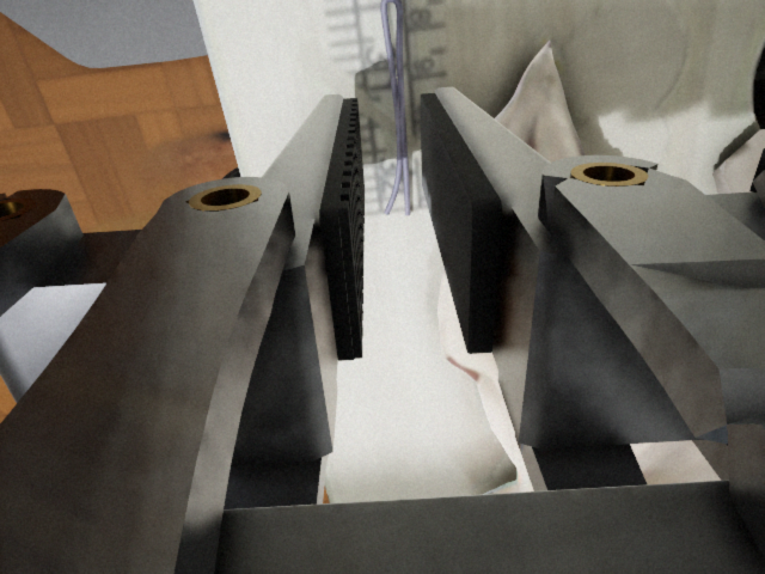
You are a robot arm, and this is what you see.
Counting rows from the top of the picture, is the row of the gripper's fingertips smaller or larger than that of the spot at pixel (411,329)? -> The row number is smaller for the gripper's fingertips.
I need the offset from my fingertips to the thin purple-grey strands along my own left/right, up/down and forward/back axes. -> 0.2 centimetres right, 0.7 centimetres up and 1.4 centimetres forward to get there.
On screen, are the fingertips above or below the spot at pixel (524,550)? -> The fingertips appear above the spot at pixel (524,550) in the camera image.
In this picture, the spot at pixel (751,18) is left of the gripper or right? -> right
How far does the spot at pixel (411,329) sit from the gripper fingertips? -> The gap is 6.4 centimetres.
